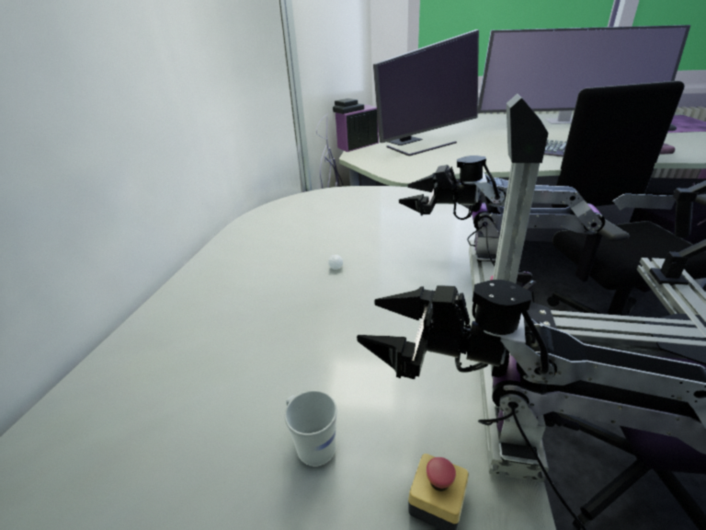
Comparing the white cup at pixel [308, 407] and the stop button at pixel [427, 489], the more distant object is the white cup.
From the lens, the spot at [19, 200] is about 74.1 cm away.
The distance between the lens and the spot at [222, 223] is 144.5 cm.
